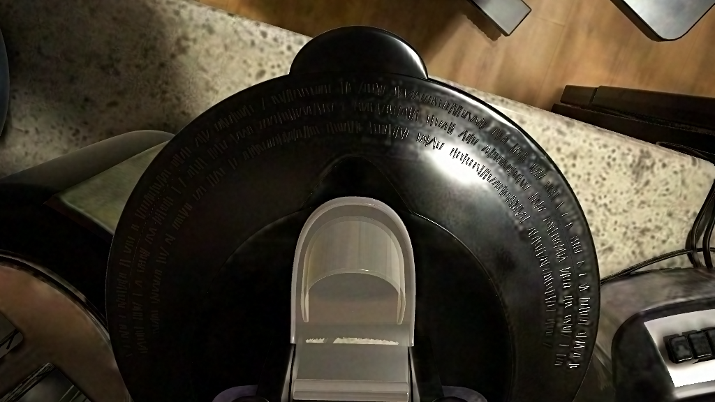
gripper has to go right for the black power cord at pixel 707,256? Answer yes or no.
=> Yes.
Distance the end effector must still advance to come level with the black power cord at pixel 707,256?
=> About 22.8 cm.
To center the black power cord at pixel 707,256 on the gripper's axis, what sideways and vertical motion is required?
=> Right by 27.0 cm / down by 4.7 cm.
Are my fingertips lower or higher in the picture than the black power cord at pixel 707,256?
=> Lower.
